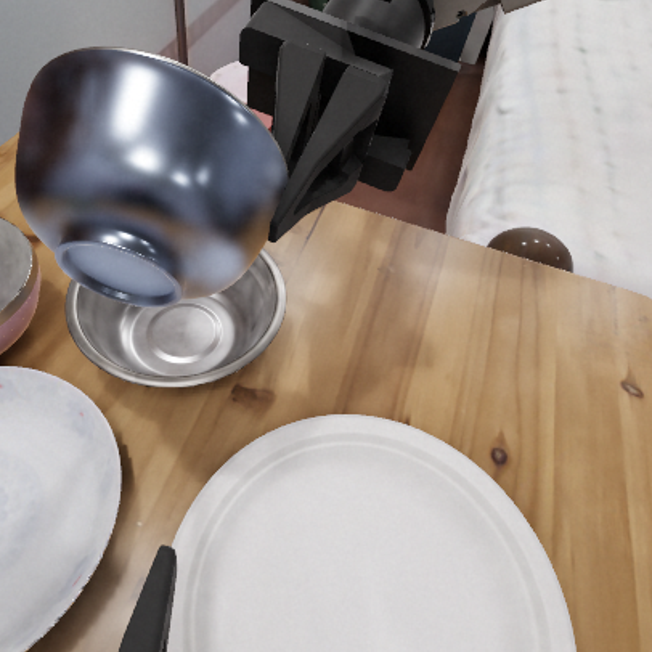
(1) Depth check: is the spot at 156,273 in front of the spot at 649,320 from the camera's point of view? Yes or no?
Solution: yes
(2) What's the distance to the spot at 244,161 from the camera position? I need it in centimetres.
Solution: 18.1
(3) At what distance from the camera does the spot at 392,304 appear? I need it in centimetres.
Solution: 44.9
